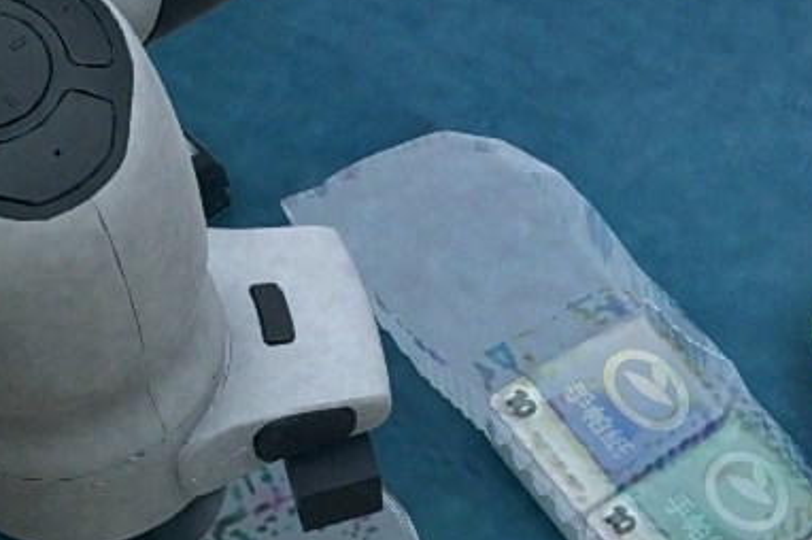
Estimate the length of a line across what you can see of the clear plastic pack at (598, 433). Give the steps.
True size ≈ 8.9 cm
Edge pixels: (529, 493), (709, 338)
Apparent size = √((709 − 529)² + (493 − 338)²) = 238 px
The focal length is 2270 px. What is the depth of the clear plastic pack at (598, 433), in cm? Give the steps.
Depth = focal length × true size / apparent size = 2270 × 8.9 / 238 = 84.9 cm
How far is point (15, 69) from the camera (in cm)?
53.0
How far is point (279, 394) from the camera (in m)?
0.649
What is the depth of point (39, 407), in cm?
57.8
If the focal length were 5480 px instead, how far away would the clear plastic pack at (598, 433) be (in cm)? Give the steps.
Depth = focal length × true size / apparent size = 5480 × 8.9 / 238 = 204.9 cm
